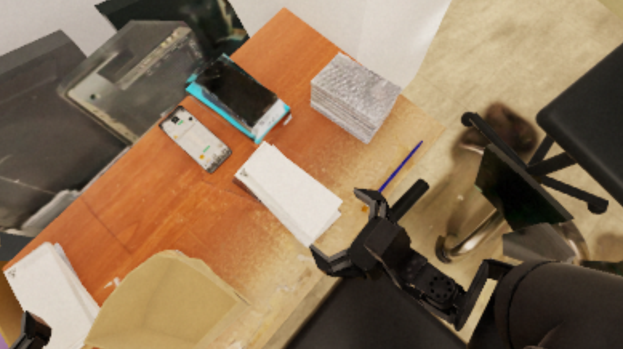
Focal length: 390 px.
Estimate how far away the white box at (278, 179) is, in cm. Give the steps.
Physical size ≈ 18.3 cm
Opposite edges: (250, 157), (328, 220)
Apparent size = √((328 − 250)² + (220 − 157)²) = 100 px
Distance from the camera = focal length × physical size / apparent size = 390 × 18.3 / 100 = 71.4 cm
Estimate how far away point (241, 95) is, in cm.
76.9
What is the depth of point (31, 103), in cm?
59.0
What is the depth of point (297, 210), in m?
0.69
